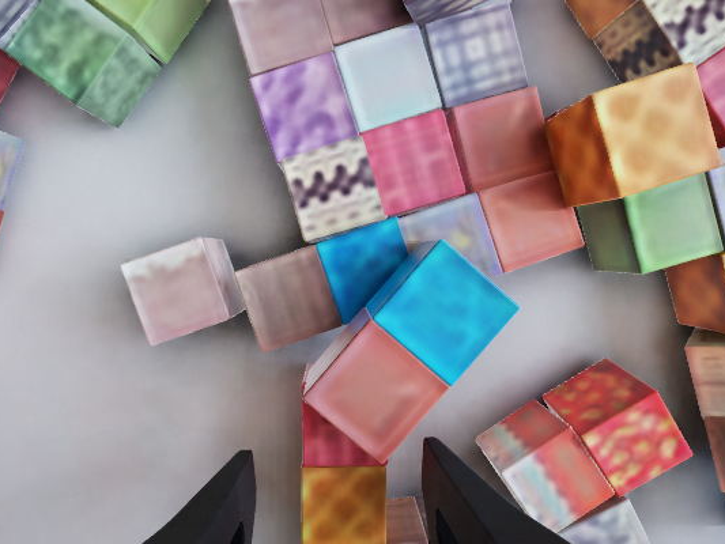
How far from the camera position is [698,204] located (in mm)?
109

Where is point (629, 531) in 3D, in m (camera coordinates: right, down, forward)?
(0.063, 0.061, 0.112)

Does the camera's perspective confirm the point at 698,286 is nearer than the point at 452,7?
No

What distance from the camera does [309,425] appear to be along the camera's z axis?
0.106 m

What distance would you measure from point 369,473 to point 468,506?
1.55 inches

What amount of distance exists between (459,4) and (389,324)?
0.230 ft

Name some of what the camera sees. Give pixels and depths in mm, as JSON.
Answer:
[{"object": "yellow block", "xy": [650, 138], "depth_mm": 87}, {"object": "pale pink block", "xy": [170, 278], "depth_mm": 103}]

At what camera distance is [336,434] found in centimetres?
10.7

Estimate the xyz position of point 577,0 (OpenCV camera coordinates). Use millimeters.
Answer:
(55, -70, 121)

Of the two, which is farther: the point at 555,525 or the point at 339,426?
the point at 555,525

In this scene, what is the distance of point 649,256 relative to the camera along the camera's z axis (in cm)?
10.9

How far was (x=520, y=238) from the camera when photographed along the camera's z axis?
107mm

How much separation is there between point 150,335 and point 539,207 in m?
0.094

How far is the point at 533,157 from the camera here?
0.349ft

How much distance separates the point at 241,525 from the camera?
0.093m

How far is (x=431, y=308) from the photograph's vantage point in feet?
0.283

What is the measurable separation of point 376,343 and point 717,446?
0.097 m
